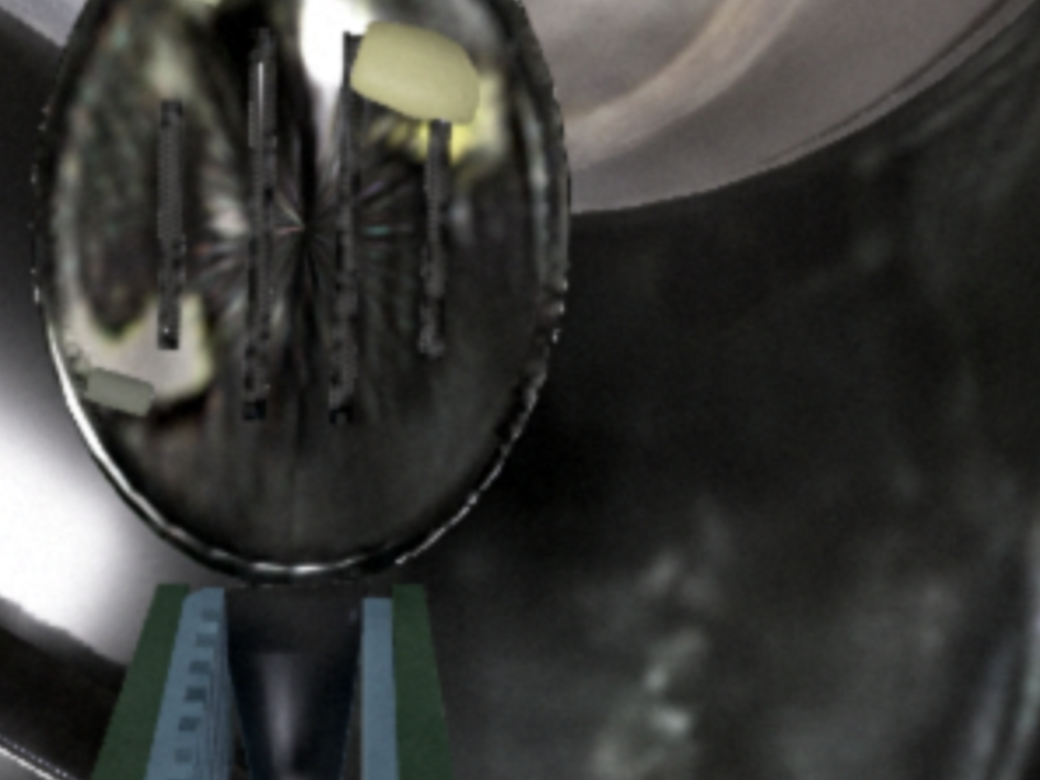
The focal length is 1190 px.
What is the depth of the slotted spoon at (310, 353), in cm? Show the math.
True span ≈ 5.5 cm
Edge pixels: (49, 353), (548, 353)
Apparent span = 548 − 49 = 499 px
Depth = focal length × true span ÷ apparent span = 1190 × 5.5 ÷ 499 = 13.1 cm
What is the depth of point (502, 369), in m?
0.132
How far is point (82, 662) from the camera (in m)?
0.181
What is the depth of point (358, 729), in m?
0.182
